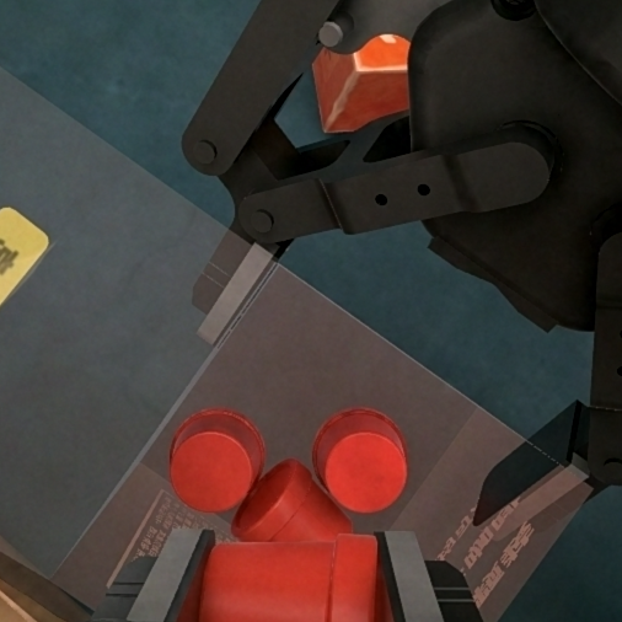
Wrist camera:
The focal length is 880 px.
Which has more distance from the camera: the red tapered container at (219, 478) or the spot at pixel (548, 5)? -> The more distant is the red tapered container at (219, 478).
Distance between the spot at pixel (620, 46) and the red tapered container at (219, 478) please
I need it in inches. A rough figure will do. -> Somewhere around 7 inches.
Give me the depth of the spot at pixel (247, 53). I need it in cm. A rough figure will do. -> 17 centimetres from the camera.
